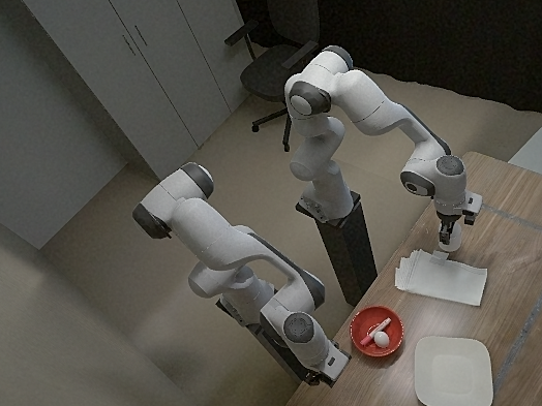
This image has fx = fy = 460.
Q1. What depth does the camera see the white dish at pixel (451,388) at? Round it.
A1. approximately 1.3 meters

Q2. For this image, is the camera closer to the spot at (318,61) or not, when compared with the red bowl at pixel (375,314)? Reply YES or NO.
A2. YES

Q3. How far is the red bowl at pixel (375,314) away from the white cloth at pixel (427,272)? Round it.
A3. approximately 0.2 meters

